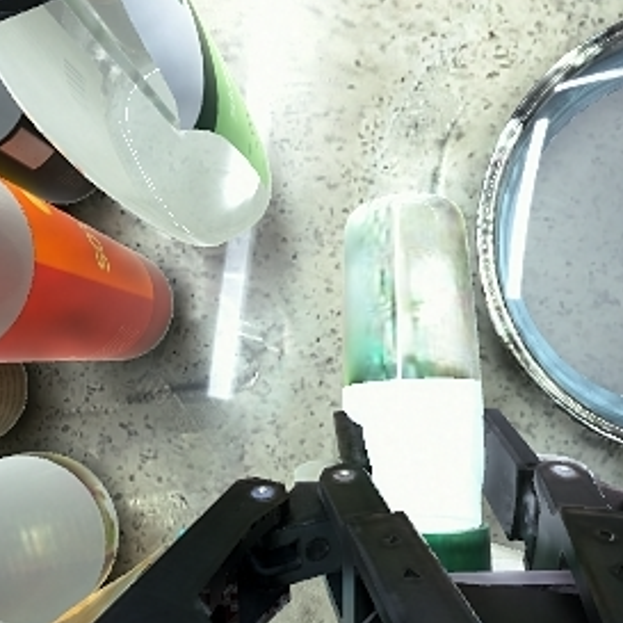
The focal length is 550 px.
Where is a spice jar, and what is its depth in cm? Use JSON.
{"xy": [416, 249], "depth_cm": 15.4}
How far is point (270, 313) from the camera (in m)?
0.275
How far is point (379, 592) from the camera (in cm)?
8.4
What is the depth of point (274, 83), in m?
0.274
